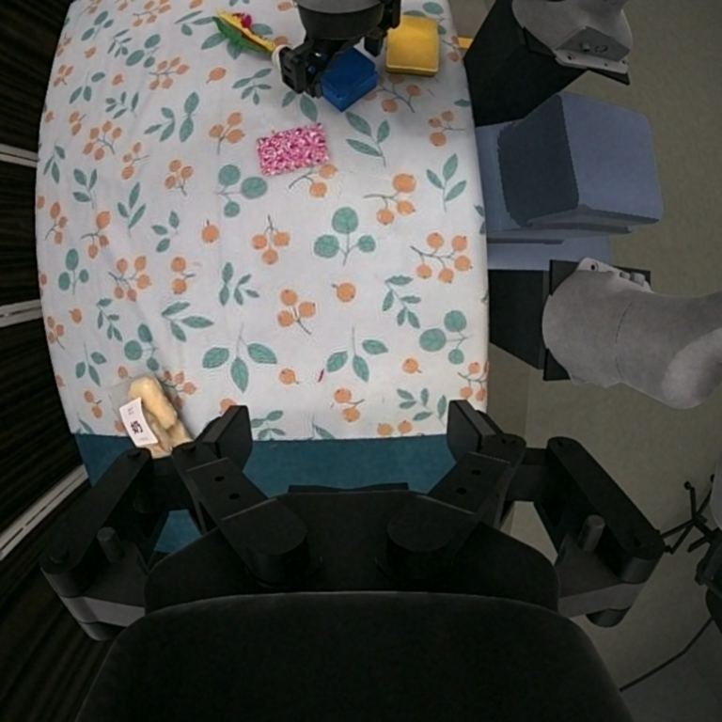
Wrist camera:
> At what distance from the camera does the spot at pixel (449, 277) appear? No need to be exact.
around 17 inches
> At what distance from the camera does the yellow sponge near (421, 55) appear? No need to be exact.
around 13 inches
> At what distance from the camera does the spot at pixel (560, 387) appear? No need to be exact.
around 49 inches
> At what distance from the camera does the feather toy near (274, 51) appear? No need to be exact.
around 12 inches
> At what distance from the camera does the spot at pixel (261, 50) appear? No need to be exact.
around 13 inches
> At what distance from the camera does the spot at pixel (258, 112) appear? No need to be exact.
around 14 inches
